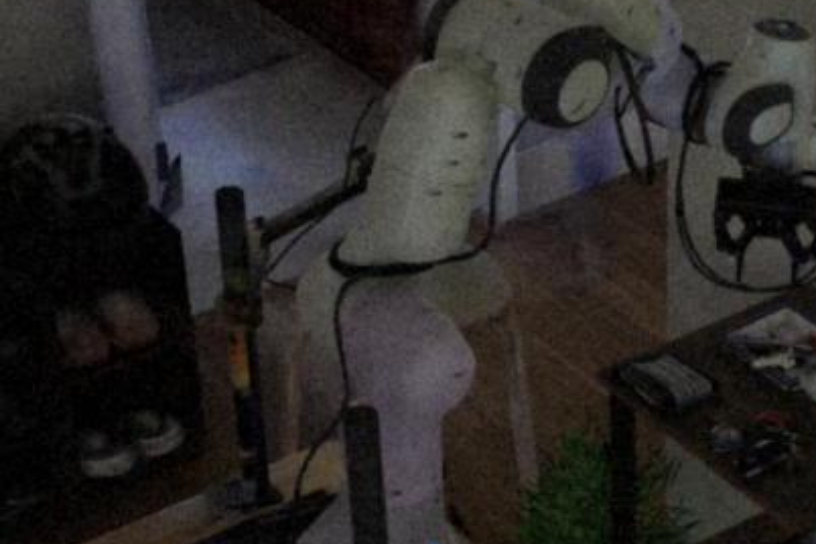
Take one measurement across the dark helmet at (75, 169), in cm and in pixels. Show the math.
True size ≈ 23.5 cm
Edge pixels: (75, 115), (75, 255)
Size in the image = 255 − 115 = 140 px
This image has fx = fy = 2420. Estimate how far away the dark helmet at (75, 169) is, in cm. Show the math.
Depth = focal length × true size ÷ size in the image = 2420 × 23.5 ÷ 140 = 406.2 cm
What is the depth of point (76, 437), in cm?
404.0
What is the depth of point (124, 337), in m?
4.041
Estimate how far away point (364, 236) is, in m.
2.484
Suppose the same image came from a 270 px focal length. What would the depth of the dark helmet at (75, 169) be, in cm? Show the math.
Depth = focal length × true size ÷ size in the image = 270 × 23.5 ÷ 140 = 45.3 cm
